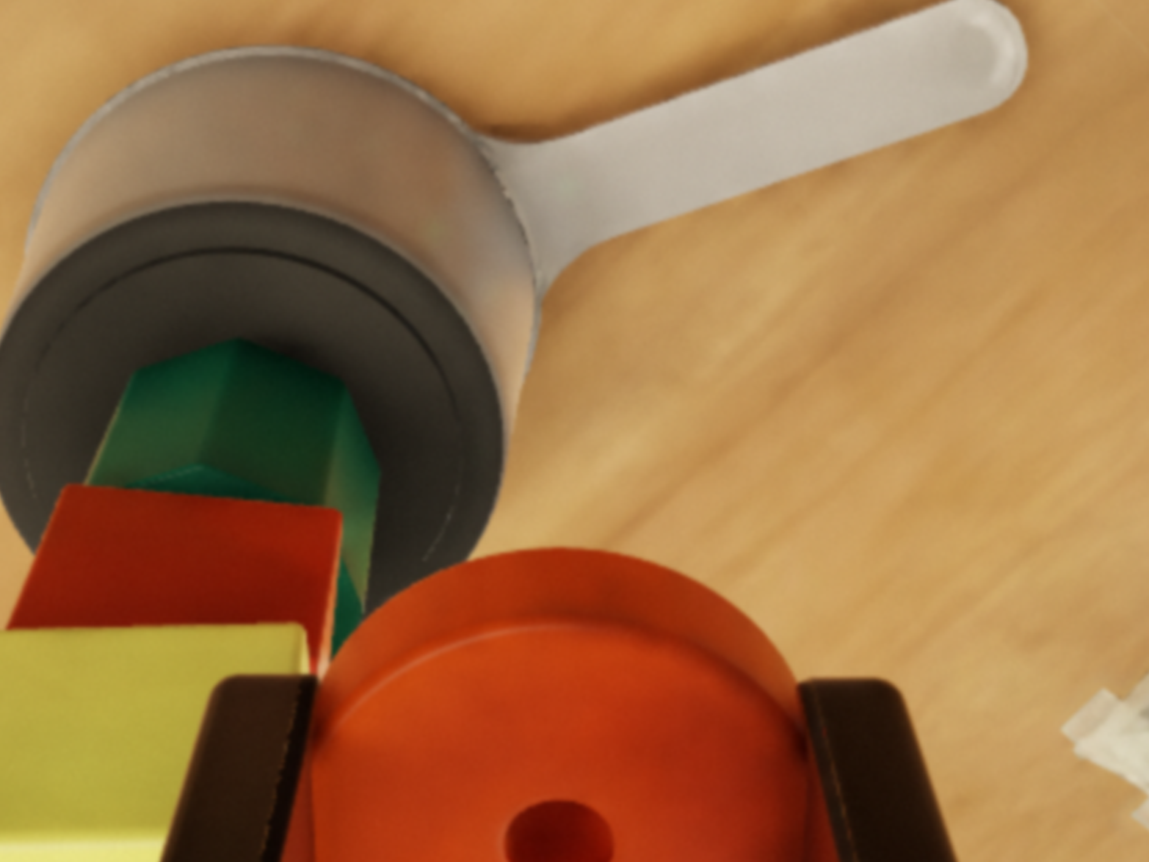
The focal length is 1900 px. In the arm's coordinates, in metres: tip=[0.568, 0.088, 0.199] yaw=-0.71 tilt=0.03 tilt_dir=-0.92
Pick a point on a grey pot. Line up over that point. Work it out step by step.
Grey pot: at (321, 200)
Going straight down, the gripper lands at: (523, 53)
Gap right in the image: about -0.028 m
Gap up in the image: about -0.006 m
Image right, in the arm's axes = (cos(yaw), sin(yaw)) = (cos(-0.71), sin(-0.71)) = (0.758, -0.652)
Image up, in the arm's axes = (-sin(yaw), cos(yaw)) = (0.652, 0.758)
Move = gap right * image right + gap up * image up = -0.028 * (0.758, -0.652) + (-0.006) * (0.652, 0.758) = (-0.025, 0.014) m
Goal = tip + move = (0.568, 0.088) + (-0.025, 0.014) = (0.543, 0.102) m
Distance to move = sqrt((-0.025)^2 + 0.014^2) = 0.029 m
Already lined up (within 0.02 m)? 0.029 >= 0.02, so no
